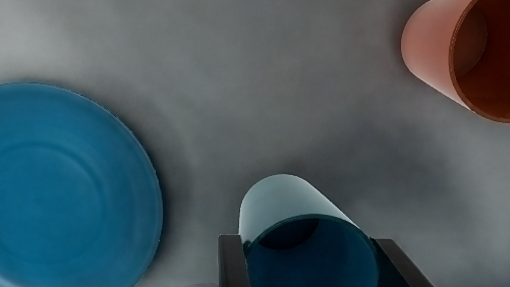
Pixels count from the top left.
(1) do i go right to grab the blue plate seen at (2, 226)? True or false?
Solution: false
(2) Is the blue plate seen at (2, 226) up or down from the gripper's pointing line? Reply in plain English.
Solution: It's down in the gripper's frame.
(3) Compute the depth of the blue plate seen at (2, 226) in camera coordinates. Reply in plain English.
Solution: Approximately 8.6 inches.
